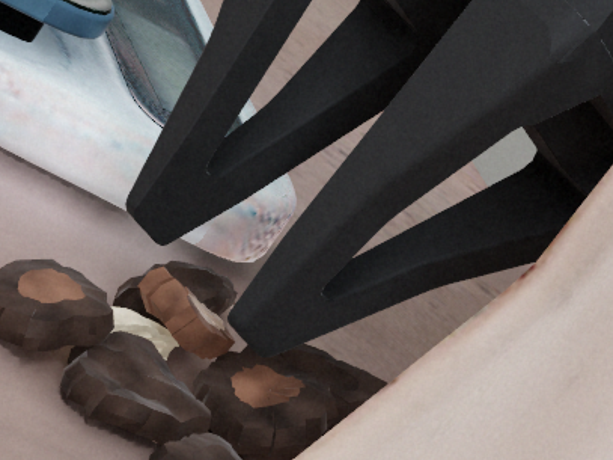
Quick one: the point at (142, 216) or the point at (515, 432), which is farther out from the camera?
the point at (142, 216)
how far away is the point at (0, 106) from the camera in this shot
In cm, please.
68.5 cm
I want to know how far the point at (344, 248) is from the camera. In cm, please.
62.0 cm
